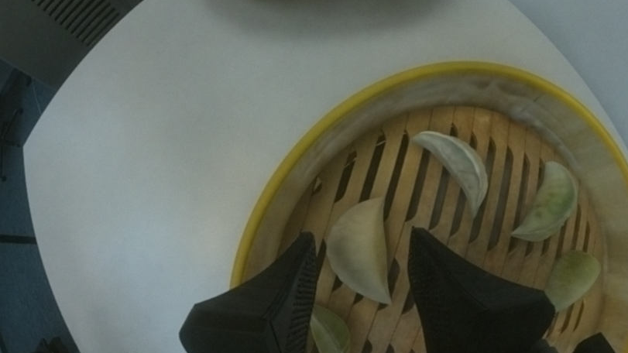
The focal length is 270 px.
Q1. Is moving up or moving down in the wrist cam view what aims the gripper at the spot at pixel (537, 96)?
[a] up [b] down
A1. a

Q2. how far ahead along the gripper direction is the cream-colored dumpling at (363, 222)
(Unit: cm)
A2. 1.3 centimeters.

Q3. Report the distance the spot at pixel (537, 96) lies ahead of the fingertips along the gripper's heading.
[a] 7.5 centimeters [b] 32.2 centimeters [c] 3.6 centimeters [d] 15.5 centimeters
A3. c

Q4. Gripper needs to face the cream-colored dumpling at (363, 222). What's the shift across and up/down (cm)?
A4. 0.2 centimeters to the right, 0.6 centimeters up.

